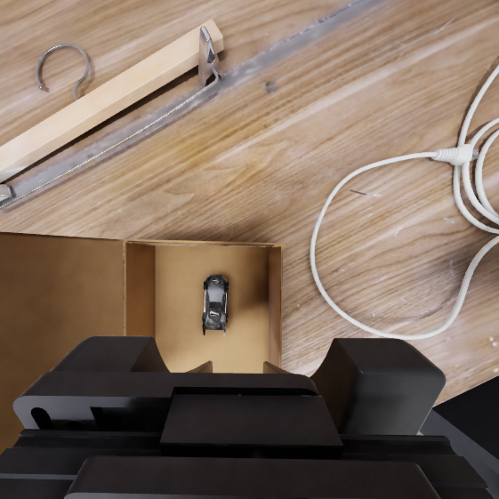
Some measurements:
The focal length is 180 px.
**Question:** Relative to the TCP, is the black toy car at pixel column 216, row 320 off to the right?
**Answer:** no

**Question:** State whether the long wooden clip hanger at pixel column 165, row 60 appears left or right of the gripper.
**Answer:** Left, no doubt.

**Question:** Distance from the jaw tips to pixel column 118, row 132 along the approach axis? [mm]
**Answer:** 155mm more.

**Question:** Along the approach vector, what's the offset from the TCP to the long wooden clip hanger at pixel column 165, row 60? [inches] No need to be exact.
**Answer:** Around 6in forward.

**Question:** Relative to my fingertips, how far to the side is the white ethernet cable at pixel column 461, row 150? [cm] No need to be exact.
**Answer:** That's 25cm right.

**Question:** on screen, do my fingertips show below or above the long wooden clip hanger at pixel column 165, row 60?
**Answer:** In the image, the fingertips are below the long wooden clip hanger at pixel column 165, row 60.

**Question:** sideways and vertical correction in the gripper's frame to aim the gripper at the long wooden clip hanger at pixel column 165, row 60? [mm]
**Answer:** It's 80mm left and 265mm up.

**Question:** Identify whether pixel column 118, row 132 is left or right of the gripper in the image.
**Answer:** Pretty sure it's left.

